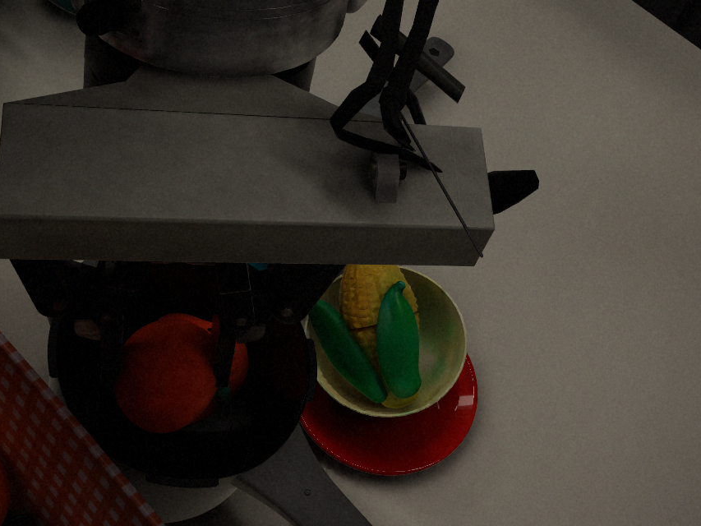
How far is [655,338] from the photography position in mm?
666

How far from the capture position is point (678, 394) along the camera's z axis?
650 millimetres

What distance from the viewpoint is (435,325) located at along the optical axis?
61.2cm

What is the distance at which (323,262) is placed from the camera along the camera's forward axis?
1.083ft

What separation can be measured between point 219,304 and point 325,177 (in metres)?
0.17

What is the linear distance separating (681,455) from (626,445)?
31mm

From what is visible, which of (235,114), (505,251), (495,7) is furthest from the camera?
(495,7)

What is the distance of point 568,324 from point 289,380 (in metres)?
0.19

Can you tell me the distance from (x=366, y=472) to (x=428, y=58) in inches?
10.09

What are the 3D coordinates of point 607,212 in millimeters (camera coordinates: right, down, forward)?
(154, -30, 704)

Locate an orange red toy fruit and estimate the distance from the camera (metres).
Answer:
(150, 373), 0.476 metres

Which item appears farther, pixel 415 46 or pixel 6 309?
pixel 6 309

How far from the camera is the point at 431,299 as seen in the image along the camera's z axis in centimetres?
60.8

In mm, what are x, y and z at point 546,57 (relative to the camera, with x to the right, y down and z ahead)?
(125, -132, 757)

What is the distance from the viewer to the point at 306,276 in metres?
0.45

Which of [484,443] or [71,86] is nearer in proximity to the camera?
[484,443]

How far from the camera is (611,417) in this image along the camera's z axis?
0.64m

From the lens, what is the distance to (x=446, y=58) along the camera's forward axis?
71.2cm
